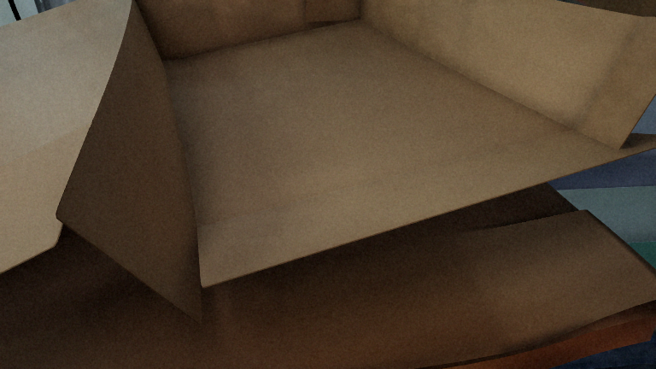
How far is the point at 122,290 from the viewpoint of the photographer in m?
0.178

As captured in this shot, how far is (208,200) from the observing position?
210 mm

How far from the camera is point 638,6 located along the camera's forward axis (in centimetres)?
51.4

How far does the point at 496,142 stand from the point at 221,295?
143 mm

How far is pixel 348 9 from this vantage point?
16.70 inches

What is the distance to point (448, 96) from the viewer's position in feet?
0.909

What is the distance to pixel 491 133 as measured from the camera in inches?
9.14

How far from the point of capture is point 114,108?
0.185 m

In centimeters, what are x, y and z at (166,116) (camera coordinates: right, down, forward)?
(-9.0, -3.8, 26.3)

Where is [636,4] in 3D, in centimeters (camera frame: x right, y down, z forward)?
(33.9, -19.7, 51.7)

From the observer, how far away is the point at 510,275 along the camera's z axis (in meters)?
0.172

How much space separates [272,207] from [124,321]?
70 mm

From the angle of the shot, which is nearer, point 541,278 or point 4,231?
point 4,231

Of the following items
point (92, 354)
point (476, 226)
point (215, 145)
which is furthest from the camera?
point (215, 145)

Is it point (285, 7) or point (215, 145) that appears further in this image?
point (285, 7)

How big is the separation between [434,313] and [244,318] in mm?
66

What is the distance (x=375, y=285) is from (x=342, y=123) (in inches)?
4.51

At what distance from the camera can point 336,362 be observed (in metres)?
0.149

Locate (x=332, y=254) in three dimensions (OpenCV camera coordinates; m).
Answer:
(0.002, 0.028, 0.188)

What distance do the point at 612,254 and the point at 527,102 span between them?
10.8 cm

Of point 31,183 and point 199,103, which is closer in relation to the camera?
point 31,183

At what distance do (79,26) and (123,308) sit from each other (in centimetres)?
24.4

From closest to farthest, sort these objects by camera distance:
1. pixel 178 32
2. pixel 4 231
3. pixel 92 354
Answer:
pixel 4 231 → pixel 92 354 → pixel 178 32
